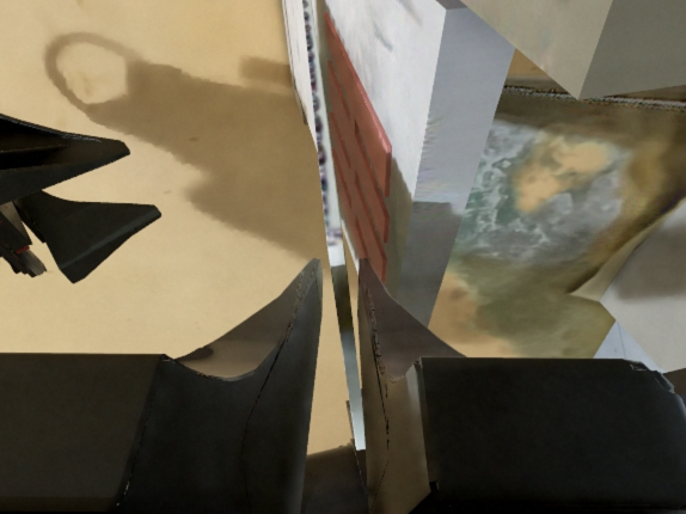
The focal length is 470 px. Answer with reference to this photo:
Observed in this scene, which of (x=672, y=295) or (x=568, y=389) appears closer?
(x=568, y=389)

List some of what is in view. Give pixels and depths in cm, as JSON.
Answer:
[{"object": "white board", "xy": [330, 183], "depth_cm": 14.1}]

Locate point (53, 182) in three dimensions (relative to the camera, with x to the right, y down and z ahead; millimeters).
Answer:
(-175, -45, 291)

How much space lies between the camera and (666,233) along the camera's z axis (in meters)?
0.79

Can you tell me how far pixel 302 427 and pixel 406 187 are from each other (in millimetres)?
78

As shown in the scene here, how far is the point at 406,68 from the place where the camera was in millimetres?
129

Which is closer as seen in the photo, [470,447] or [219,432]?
[470,447]

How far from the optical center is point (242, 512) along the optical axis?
0.209 feet

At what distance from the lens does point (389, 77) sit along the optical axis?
0.484ft

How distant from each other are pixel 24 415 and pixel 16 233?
320 mm

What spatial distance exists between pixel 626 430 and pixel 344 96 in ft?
0.70

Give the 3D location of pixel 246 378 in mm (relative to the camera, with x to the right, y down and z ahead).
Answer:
(-13, 16, 63)

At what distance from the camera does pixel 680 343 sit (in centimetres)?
82.3

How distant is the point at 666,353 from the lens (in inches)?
33.81

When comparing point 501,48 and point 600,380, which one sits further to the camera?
point 501,48

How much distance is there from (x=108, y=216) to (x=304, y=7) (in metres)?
0.23

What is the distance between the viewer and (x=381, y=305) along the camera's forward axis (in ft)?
0.34

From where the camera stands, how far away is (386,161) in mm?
163
